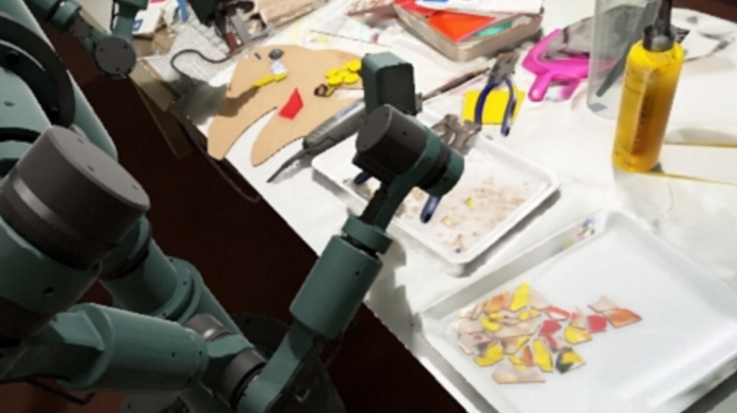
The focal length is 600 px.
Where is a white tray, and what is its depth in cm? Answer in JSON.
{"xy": [589, 261], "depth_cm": 73.7}
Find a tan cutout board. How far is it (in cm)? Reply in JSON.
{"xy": [247, 103], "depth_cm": 114.0}
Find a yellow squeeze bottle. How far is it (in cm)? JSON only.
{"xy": [649, 132], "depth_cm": 74.8}
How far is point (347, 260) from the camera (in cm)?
57.5
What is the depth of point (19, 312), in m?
0.338
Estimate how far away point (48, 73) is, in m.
0.506
